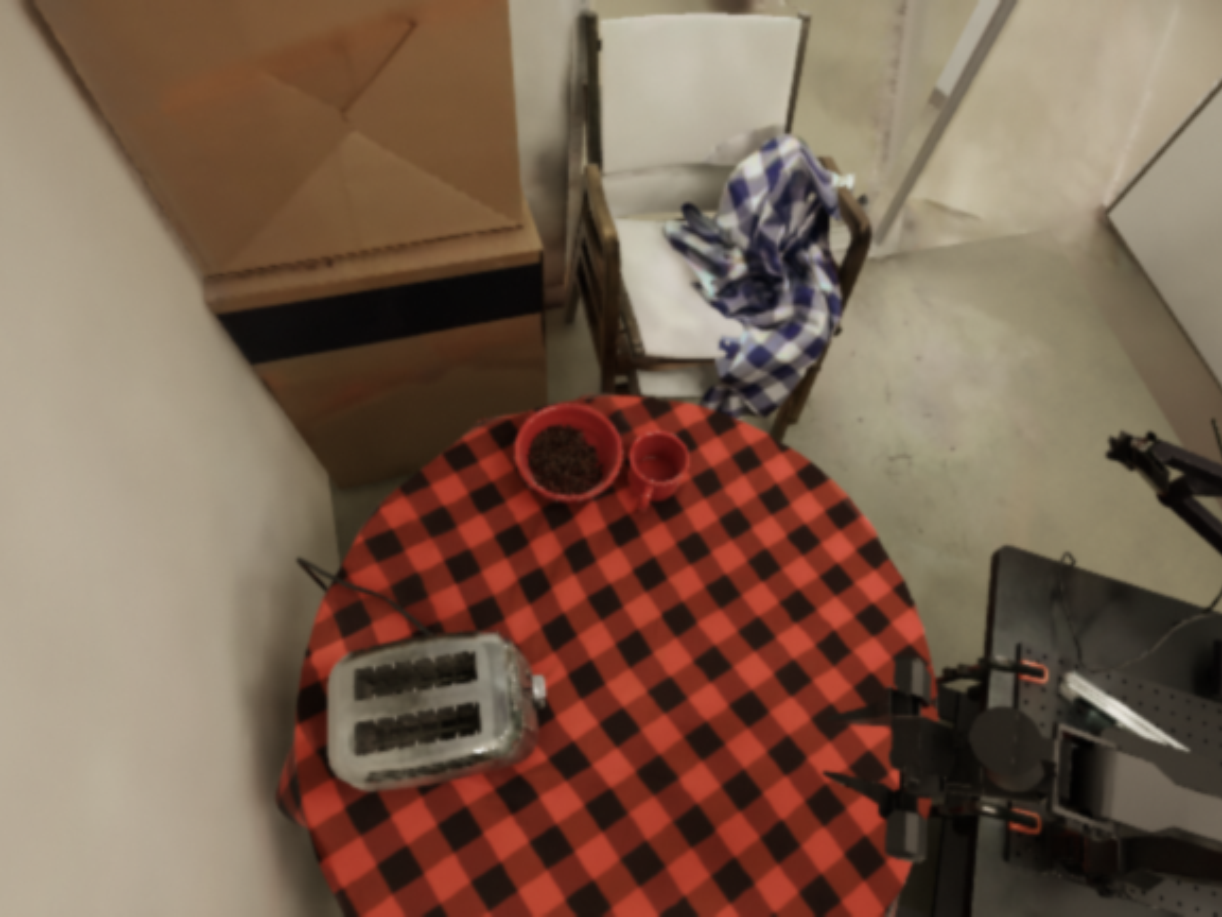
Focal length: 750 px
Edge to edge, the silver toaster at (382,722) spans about 0.24 m.
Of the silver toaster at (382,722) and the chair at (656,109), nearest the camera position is the silver toaster.
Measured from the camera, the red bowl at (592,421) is 1.19 m away.
